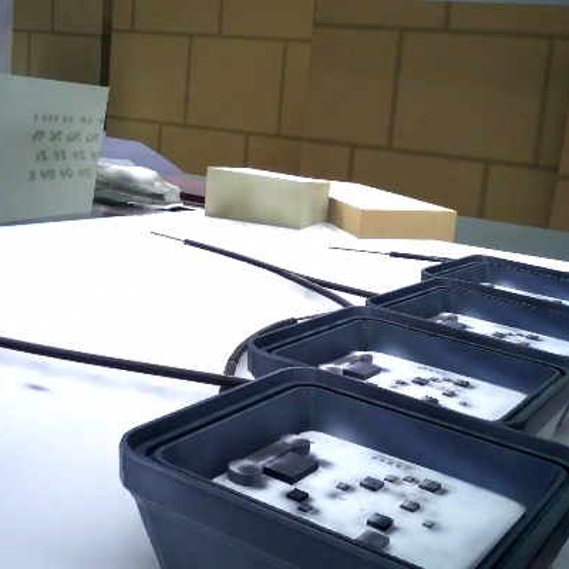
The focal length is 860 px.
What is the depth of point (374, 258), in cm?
83.5
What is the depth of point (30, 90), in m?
0.894
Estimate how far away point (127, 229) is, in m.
0.865
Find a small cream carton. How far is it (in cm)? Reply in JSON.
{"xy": [295, 197], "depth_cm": 95.5}
